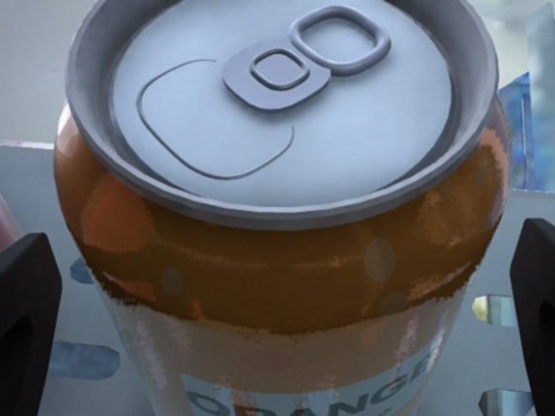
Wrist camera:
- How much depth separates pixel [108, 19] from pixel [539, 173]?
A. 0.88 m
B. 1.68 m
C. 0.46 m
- C
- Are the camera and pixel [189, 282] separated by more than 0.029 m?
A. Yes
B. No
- A
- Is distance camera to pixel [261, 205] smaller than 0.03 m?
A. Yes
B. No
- B
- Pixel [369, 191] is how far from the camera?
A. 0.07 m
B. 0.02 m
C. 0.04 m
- A
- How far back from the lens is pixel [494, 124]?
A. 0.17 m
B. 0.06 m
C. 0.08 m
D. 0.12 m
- C
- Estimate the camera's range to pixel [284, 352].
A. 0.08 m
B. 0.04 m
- A
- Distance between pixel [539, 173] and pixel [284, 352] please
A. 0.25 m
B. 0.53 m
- B
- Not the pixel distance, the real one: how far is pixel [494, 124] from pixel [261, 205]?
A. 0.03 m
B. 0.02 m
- A
